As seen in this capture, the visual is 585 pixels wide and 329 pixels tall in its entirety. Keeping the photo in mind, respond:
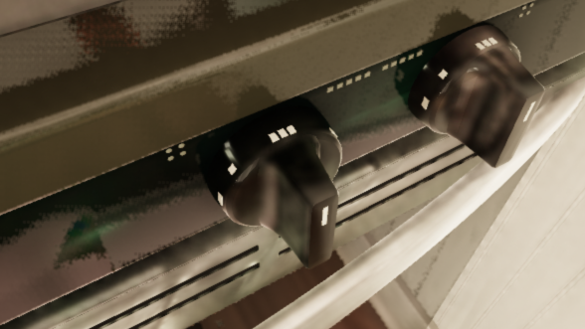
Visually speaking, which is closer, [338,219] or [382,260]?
[382,260]

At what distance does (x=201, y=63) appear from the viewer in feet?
0.512

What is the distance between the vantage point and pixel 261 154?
0.197 metres

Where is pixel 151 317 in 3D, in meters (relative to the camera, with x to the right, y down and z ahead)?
(-0.066, 0.072, 0.280)

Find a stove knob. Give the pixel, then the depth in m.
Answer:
(266, 173), 0.199 m

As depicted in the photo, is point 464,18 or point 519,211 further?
point 519,211

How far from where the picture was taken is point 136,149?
165 millimetres

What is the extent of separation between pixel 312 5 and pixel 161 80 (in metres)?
0.051

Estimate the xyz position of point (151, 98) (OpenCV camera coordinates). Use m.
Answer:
(-0.037, -0.018, 0.153)

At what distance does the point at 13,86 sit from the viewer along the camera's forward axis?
0.488 feet

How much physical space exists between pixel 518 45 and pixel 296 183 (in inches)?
5.66

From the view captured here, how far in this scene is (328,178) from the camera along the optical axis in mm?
190

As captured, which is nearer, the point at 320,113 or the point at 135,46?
the point at 135,46

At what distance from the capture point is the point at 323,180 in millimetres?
189

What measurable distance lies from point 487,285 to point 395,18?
1.905ft

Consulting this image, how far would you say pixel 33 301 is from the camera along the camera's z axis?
219 mm

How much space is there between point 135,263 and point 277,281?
0.337 feet

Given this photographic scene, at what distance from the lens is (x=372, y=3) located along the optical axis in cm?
17.2
